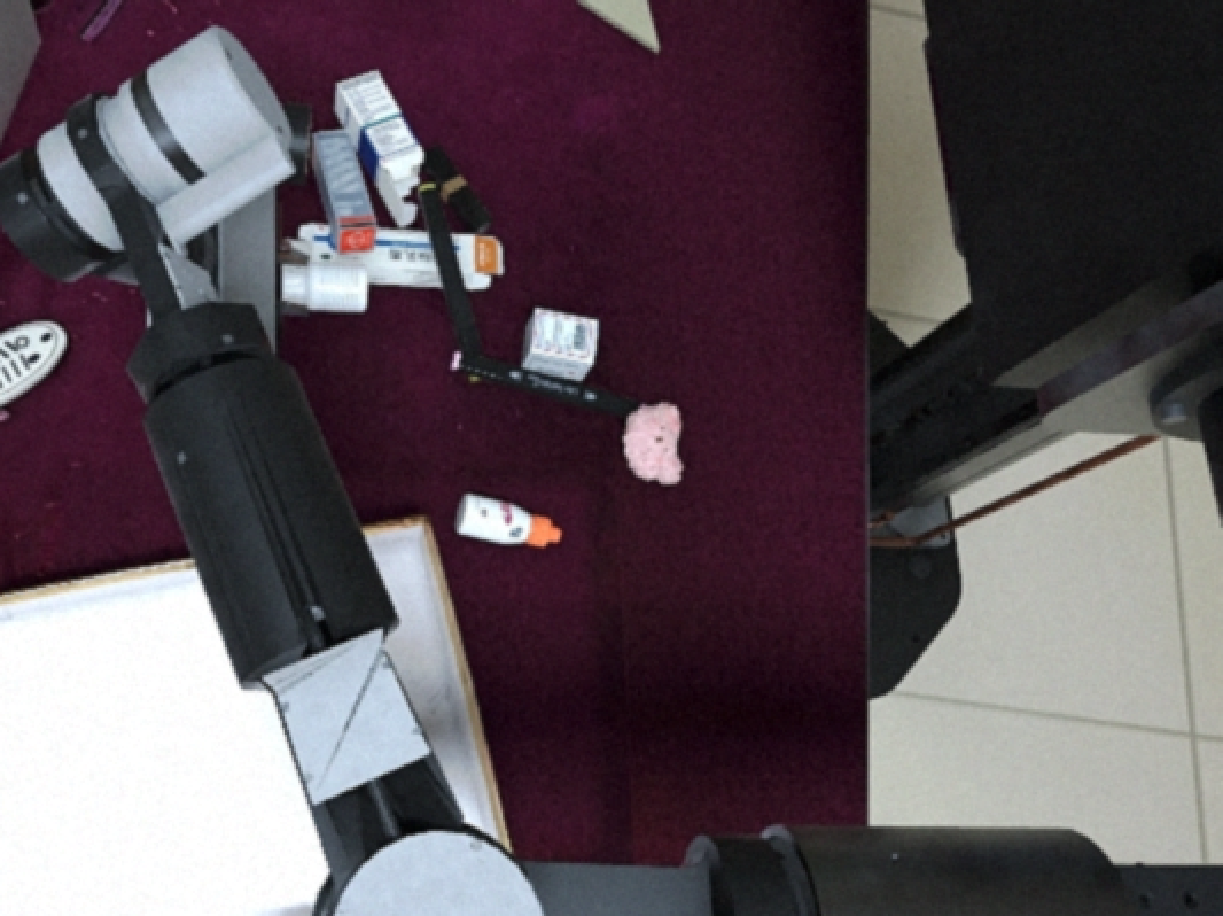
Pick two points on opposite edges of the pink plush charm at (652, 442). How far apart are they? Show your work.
True span ≈ 5.1 cm
Edges: (651, 406), (654, 477)
Span in pixels = sqrt((654 - 651)^2 + (477 - 406)^2) = 71 px
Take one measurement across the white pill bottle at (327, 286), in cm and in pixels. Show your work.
True span ≈ 4.2 cm
Edges: (305, 286), (367, 286)
Span in pixels = 367 - 305 = 62 px
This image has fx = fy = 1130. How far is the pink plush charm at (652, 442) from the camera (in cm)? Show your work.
Depth = focal length * true span / span in pixels = 1130 * 5.1 / 71 = 81.2 cm
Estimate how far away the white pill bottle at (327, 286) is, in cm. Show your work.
Depth = focal length * true span / span in pixels = 1130 * 4.2 / 62 = 76.5 cm
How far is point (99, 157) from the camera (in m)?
0.447
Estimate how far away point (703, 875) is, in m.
0.448
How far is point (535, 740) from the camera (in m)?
0.748
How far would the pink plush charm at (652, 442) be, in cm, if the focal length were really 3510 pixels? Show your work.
Depth = focal length * true span / span in pixels = 3510 * 5.1 / 71 = 252.1 cm
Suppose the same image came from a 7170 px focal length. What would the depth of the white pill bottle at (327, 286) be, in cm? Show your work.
Depth = focal length * true span / span in pixels = 7170 * 4.2 / 62 = 485.7 cm
